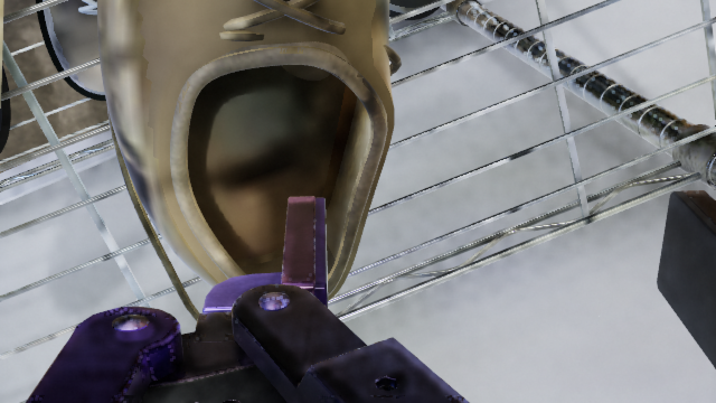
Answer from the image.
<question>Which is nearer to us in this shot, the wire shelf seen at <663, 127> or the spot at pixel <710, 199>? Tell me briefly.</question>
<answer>Looks like the spot at pixel <710, 199>.</answer>
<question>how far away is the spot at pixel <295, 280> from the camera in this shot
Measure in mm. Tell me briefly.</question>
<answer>Roughly 126 mm.</answer>
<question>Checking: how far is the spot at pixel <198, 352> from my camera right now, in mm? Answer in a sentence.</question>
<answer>Its depth is about 115 mm.</answer>
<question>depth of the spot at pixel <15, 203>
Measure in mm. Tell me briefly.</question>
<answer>Roughly 897 mm from the viewpoint.</answer>
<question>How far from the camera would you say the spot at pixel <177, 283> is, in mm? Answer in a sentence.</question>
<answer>That's 415 mm.</answer>
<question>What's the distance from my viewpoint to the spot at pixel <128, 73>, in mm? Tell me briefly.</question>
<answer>Around 307 mm.</answer>
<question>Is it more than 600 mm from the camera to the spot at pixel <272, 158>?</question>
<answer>no</answer>
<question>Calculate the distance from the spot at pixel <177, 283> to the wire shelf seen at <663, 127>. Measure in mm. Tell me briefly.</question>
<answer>roughly 299 mm</answer>
